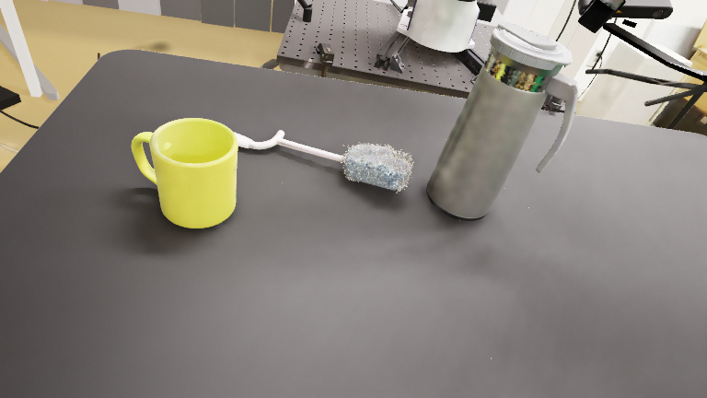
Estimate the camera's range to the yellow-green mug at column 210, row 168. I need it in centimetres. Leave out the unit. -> 42.6
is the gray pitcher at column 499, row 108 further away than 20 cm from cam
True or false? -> True
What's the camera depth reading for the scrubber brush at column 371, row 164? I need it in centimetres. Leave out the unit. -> 55.4
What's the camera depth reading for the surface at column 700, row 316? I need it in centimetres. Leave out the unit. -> 53.4
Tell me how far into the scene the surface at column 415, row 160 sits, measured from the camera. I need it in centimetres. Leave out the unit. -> 66.6
